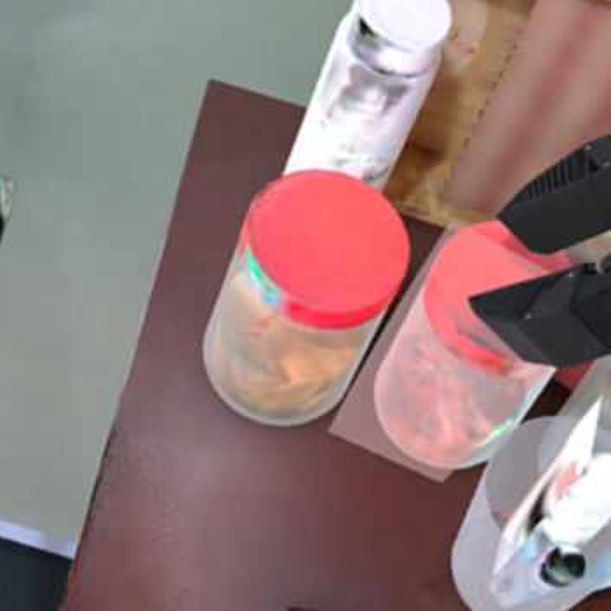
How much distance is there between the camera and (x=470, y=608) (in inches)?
35.46

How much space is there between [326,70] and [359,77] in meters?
0.03

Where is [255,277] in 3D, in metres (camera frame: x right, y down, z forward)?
(-0.021, -0.012, 0.845)

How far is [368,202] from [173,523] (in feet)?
0.55

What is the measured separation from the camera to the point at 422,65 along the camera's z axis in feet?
2.75

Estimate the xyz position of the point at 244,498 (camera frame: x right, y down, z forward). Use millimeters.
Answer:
(-27, 87, 907)

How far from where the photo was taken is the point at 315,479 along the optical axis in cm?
92.0

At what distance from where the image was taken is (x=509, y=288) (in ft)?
2.50

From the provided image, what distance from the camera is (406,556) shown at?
0.91 m

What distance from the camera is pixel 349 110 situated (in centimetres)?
86.1

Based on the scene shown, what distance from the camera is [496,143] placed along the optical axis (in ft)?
3.15

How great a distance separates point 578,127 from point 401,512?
19.7 centimetres

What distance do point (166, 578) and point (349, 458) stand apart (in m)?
0.11

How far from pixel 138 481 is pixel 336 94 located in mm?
194

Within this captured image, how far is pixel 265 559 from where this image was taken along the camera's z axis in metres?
0.89

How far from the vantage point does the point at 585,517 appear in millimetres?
825

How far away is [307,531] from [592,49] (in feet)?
0.82

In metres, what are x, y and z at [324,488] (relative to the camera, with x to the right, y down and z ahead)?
(0.009, 0.084, 0.919)
